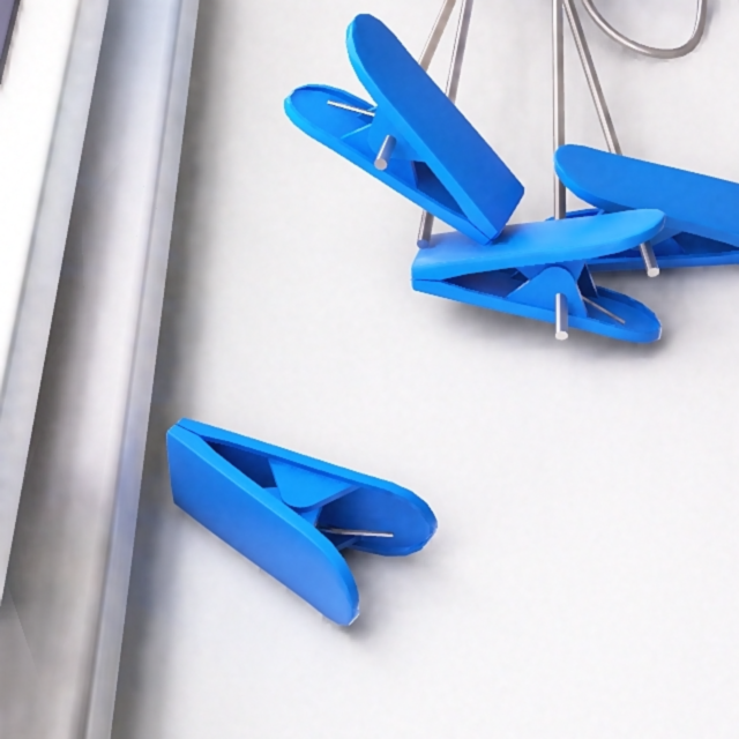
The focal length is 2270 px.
Question: In this photo, does the loose blue plastic clip at (303, 494) lie less than 20 cm from the point the shot was taken from? Answer yes or no.
Answer: No

Question: Tell me the distance from the viewpoint to the blue hanger clip at (542, 254). Report lengths in cm.
Answer: 50.1 cm

Question: Let me know the depth of point (2, 557). Report lengths in cm.
Answer: 41.9 cm

